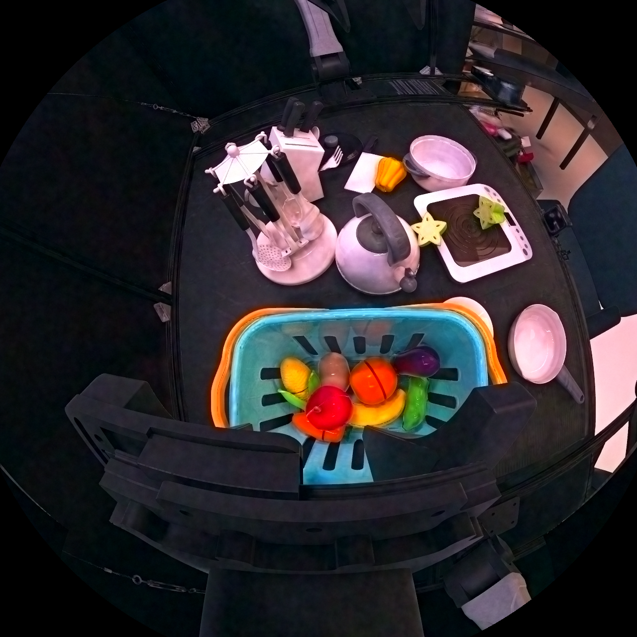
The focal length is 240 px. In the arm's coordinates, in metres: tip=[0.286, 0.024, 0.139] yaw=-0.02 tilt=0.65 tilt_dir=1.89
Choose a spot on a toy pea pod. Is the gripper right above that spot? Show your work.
Toy pea pod: pixel (419, 399)
Going straight down, the gripper lands at: (330, 408)
Error right in the picture ~ 0.103 m
Error up in the picture ~ 0.003 m
Picture right, in the arm's axes = (cos(yaw), sin(yaw)) = (cos(-0.02), sin(-0.02)) = (1.000, -0.020)
Picture up, in the arm's axes = (-sin(yaw), cos(yaw)) = (0.020, 1.000)
Move = error right * picture right + error up * picture up = 0.103 * (1.000, -0.020) + 0.003 * (0.020, 1.000) = (0.103, 0.001) m
Goal = tip + move = (0.286, 0.024) + (0.103, 0.001) = (0.389, 0.025) m
Length of the move = sqrt(0.103**2 + 0.001**2) = 0.103 m
Lined up (within 0.02 m)? 0.103 >= 0.02, so no
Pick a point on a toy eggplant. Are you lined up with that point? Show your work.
Toy eggplant: pixel (427, 358)
Going straight down, the gripper lands at: (330, 408)
Error right in the picture ~ 0.104 m
Error up in the picture ~ 0.052 m
Picture right, in the arm's axes = (cos(yaw), sin(yaw)) = (cos(-0.02), sin(-0.02)) = (1.000, -0.020)
Picture up, in the arm's axes = (-sin(yaw), cos(yaw)) = (0.020, 1.000)
Move = error right * picture right + error up * picture up = 0.104 * (1.000, -0.020) + 0.052 * (0.020, 1.000) = (0.105, 0.050) m
Goal = tip + move = (0.286, 0.024) + (0.105, 0.050) = (0.391, 0.074) m
Length of the move = sqrt(0.105**2 + 0.050**2) = 0.116 m
Lined up (within 0.02 m)? 0.116 >= 0.02, so no
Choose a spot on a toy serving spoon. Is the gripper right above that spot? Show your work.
Toy serving spoon: pixel (307, 221)
Going straight down, the gripper lands at: (330, 408)
Error right in the picture ~ -0.035 m
Error up in the picture ~ 0.232 m
Picture right, in the arm's axes = (cos(yaw), sin(yaw)) = (cos(-0.02), sin(-0.02)) = (1.000, -0.020)
Picture up, in the arm's axes = (-sin(yaw), cos(yaw)) = (0.020, 1.000)
Move = error right * picture right + error up * picture up = -0.035 * (1.000, -0.020) + 0.232 * (0.020, 1.000) = (-0.030, 0.233) m
Goal = tip + move = (0.286, 0.024) + (-0.030, 0.233) = (0.256, 0.257) m
Length of the move = sqrt((-0.030)**2 + 0.233**2) = 0.235 m
Lined up (within 0.02 m)? 0.235 >= 0.02, so no
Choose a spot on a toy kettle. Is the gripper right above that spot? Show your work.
Toy kettle: pixel (399, 269)
Going straight down, the gripper lands at: (330, 408)
Error right in the picture ~ 0.080 m
Error up in the picture ~ 0.160 m
Picture right, in the arm's axes = (cos(yaw), sin(yaw)) = (cos(-0.02), sin(-0.02)) = (1.000, -0.020)
Picture up, in the arm's axes = (-sin(yaw), cos(yaw)) = (0.020, 1.000)
Move = error right * picture right + error up * picture up = 0.080 * (1.000, -0.020) + 0.160 * (0.020, 1.000) = (0.083, 0.158) m
Goal = tip + move = (0.286, 0.024) + (0.083, 0.158) = (0.369, 0.182) m
Length of the move = sqrt(0.083**2 + 0.158**2) = 0.178 m
Lined up (within 0.02 m)? 0.178 >= 0.02, so no
